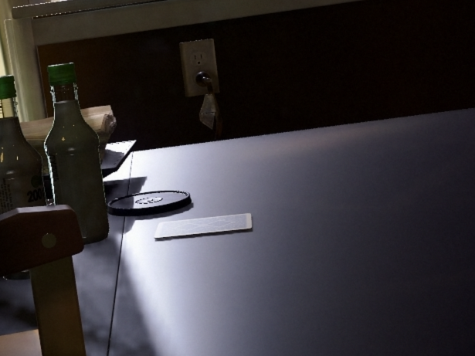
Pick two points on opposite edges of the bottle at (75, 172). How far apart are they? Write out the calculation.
Actual span ≈ 14.7 cm
Edges: (62, 84), (86, 244)
Span in the image = √((86 - 62)² + (244 - 84)²) = 162 px
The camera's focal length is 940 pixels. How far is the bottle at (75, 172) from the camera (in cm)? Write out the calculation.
Distance from the camera = focal length · actual span / span in the image = 940 · 14.7 / 162 = 85.3 cm
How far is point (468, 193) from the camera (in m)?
0.863
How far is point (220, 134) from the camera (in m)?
1.910
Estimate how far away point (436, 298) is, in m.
0.590
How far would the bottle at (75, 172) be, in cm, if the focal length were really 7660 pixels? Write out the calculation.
Distance from the camera = focal length · actual span / span in the image = 7660 · 14.7 / 162 = 695.1 cm
